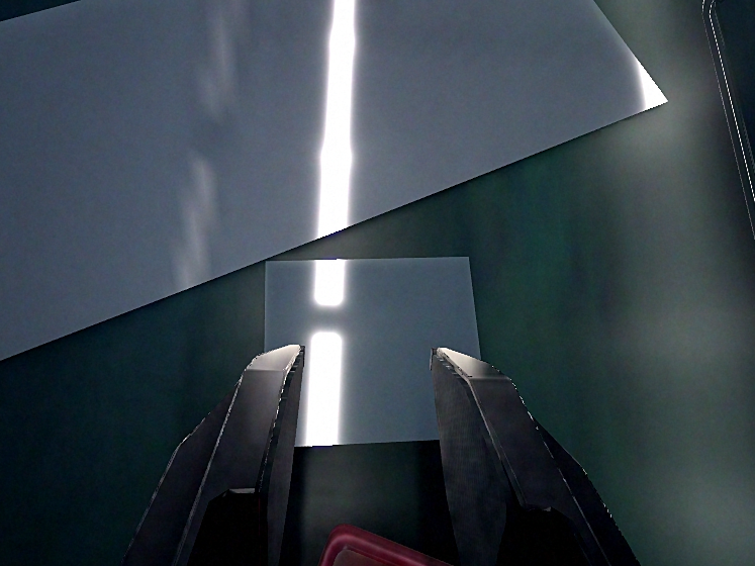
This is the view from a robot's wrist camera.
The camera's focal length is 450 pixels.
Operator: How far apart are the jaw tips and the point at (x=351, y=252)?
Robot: 4.3 centimetres
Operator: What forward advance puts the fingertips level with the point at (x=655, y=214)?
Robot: 5.4 centimetres
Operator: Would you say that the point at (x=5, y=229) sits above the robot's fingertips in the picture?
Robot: Yes
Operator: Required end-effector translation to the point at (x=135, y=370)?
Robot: Left: 6.4 centimetres, down: 1.5 centimetres, forward: 1.5 centimetres
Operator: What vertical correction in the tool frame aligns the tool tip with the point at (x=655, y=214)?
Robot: Up: 1.8 centimetres
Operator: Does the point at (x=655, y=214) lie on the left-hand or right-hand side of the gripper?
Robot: Right
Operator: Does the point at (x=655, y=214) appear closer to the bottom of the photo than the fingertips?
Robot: No
